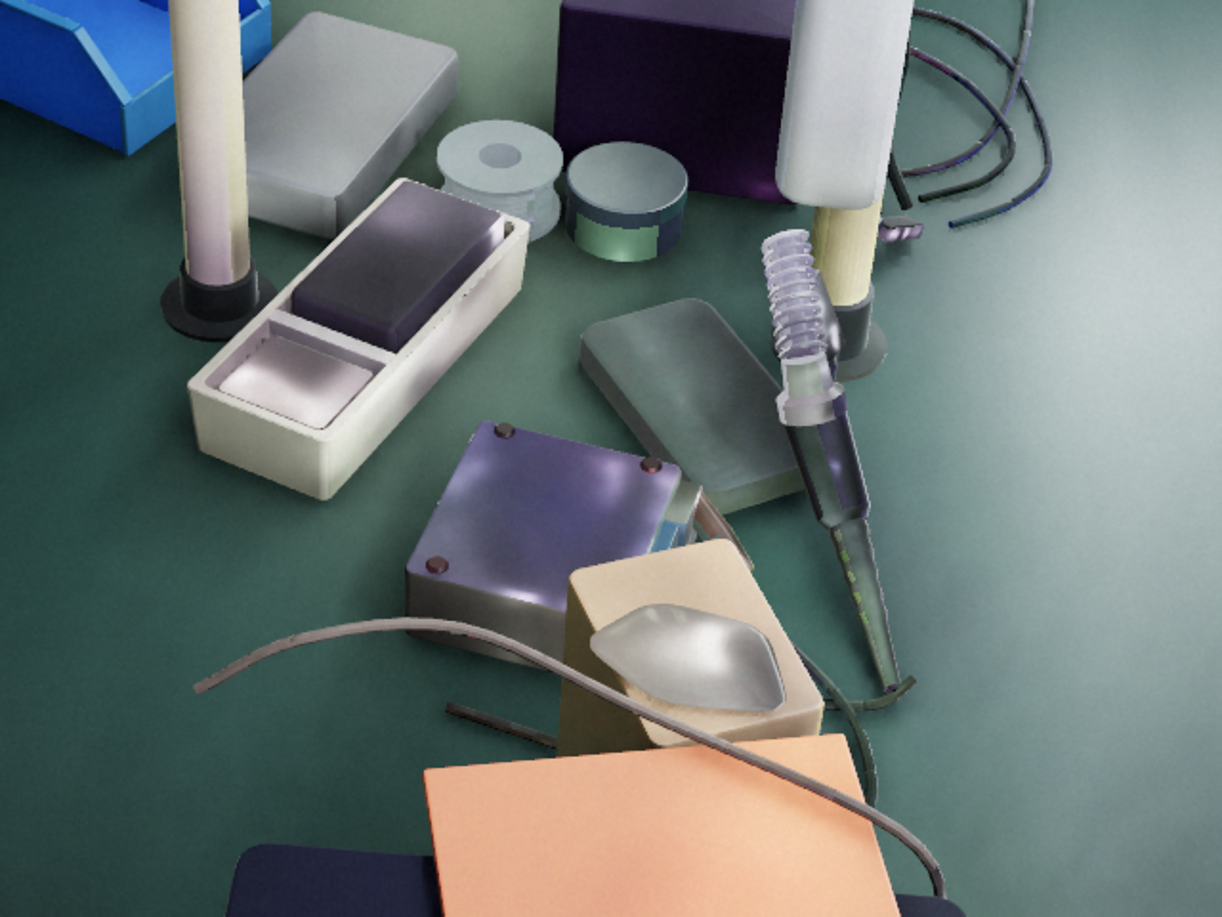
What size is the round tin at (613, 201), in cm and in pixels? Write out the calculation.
True span ~ 5.4 cm
Edge pixels: (567, 201), (685, 201)
Span in pixels = 685 - 567 = 118 px
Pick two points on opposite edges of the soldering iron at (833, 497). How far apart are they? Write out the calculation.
True span ~ 11.5 cm
Edge pixels: (800, 349), (863, 632)
Span in pixels = sqrt((863 - 800)**2 + (632 - 349)**2) = 290 px
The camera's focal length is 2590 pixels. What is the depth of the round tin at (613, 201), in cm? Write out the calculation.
Depth = focal length * true span / span in pixels = 2590 * 5.4 / 118 = 118.5 cm
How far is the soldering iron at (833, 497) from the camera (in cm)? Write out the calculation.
Depth = focal length * true span / span in pixels = 2590 * 11.5 / 290 = 102.7 cm
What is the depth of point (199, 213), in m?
1.095
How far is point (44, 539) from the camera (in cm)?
102.8
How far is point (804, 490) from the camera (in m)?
1.076
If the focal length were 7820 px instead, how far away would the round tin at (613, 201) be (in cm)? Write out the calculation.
Depth = focal length * true span / span in pixels = 7820 * 5.4 / 118 = 357.9 cm
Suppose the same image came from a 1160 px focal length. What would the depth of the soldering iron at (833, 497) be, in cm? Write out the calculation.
Depth = focal length * true span / span in pixels = 1160 * 11.5 / 290 = 46.0 cm
